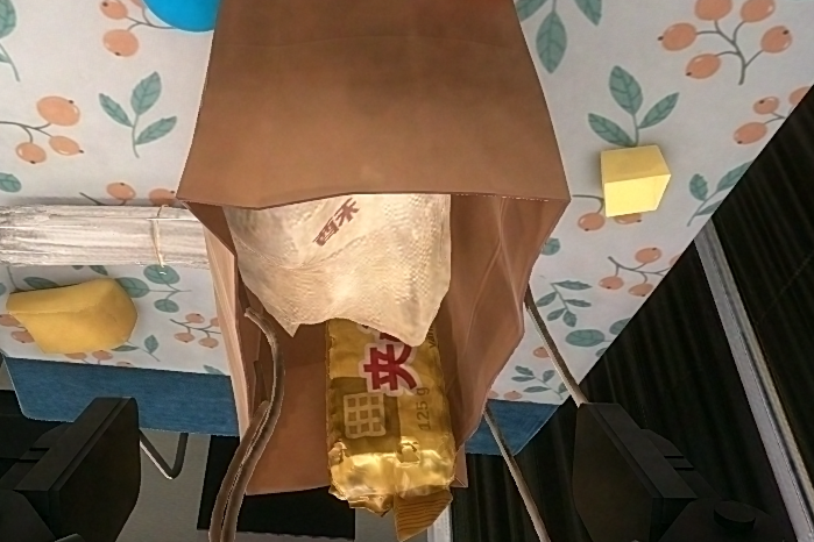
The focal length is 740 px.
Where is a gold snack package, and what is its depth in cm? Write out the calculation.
Pixel: (409, 453)
Edge pixels: (326, 430), (451, 428)
Apparent size = sqrt((451 - 326)^2 + (430 - 428)^2) = 125 px
Actual size ≈ 5.3 cm
Distance = focal length * actual size / apparent size = 740 * 5.3 / 125 = 31.4 cm
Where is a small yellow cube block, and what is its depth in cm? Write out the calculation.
Pixel: (629, 166)
Edge pixels: (602, 184), (670, 176)
Apparent size = sqrt((670 - 602)^2 + (184 - 176)^2) = 68 px
Actual size ≈ 4.5 cm
Distance = focal length * actual size / apparent size = 740 * 4.5 / 68 = 49.0 cm
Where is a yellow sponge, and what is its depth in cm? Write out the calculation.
Pixel: (94, 302)
Edge pixels: (24, 326), (136, 308)
Apparent size = sqrt((136 - 24)^2 + (326 - 308)^2) = 113 px
Actual size ≈ 9.7 cm
Distance = focal length * actual size / apparent size = 740 * 9.7 / 113 = 63.5 cm
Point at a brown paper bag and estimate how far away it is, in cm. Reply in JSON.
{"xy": [389, 105], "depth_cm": 21.6}
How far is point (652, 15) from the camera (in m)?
0.45
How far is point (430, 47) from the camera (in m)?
0.23
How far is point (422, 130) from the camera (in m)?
0.21
